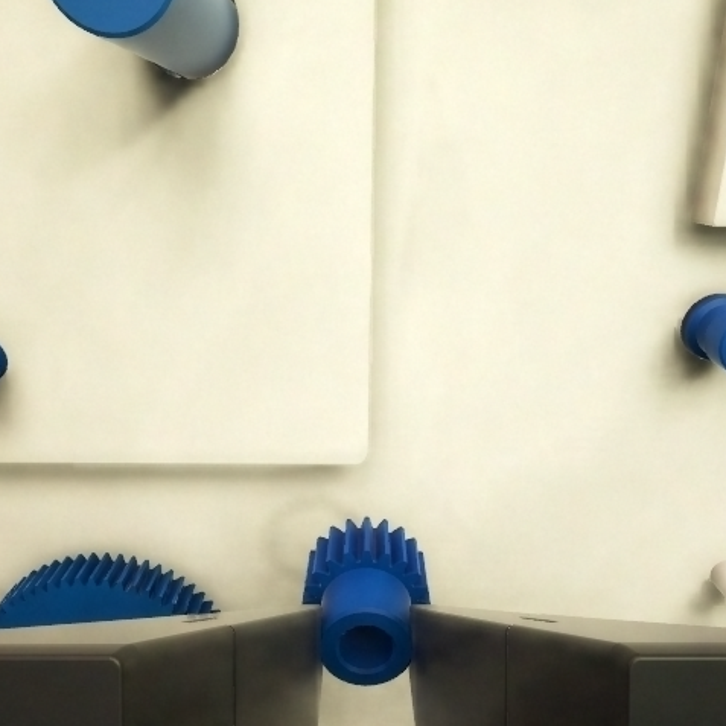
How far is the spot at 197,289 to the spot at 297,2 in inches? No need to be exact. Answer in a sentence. The estimated distance from the spot at 297,2 to the spot at 197,289 is 2 inches.
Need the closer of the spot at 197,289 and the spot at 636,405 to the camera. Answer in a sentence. Weighing the spot at 197,289 against the spot at 636,405 for camera distance, the nearer is the spot at 197,289.
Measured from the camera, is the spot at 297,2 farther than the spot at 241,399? no
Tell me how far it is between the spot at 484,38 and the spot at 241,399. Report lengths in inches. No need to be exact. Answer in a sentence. In the real scene, the spot at 484,38 and the spot at 241,399 are separated by 3 inches, point to point.
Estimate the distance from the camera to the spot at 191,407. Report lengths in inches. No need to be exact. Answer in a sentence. Seen from the camera, the spot at 191,407 lies at a depth of 5 inches.
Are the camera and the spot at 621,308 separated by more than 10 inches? no
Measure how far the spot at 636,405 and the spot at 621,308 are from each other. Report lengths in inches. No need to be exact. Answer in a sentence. The estimated distance from the spot at 621,308 to the spot at 636,405 is 1 inch.
